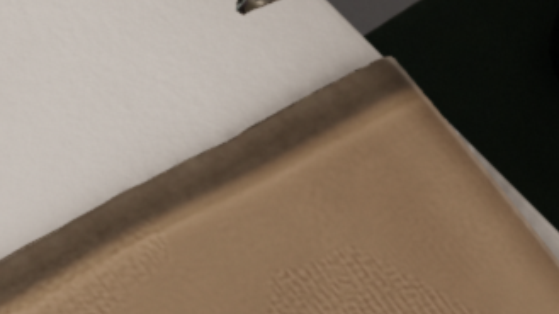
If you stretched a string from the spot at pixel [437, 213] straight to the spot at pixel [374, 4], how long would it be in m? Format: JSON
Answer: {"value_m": 0.99}
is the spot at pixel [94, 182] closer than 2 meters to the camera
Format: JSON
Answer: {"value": true}
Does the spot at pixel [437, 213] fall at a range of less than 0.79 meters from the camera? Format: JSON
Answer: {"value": false}
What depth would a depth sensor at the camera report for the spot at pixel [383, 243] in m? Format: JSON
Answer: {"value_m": 1.24}
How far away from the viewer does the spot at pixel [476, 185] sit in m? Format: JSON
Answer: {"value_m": 1.25}
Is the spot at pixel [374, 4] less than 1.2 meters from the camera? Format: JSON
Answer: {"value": false}
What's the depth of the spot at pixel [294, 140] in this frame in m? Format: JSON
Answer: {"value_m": 1.25}
